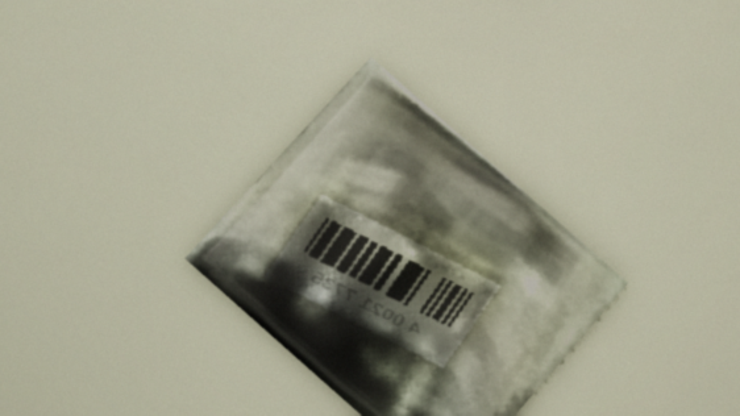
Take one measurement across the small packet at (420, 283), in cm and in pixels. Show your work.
Physical size ≈ 12.1 cm
Endpoints: (277, 157), (538, 387)
Size in the image = √((538 - 277)² + (387 - 157)²) = 348 px
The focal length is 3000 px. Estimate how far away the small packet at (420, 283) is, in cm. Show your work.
Distance from the camera = focal length × physical size / size in the image = 3000 × 12.1 / 348 = 104.3 cm
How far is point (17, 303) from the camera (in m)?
1.042
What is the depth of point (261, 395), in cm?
103.6
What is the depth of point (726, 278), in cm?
104.3
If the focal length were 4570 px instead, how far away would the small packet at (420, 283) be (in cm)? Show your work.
Distance from the camera = focal length × physical size / size in the image = 4570 × 12.1 / 348 = 158.9 cm
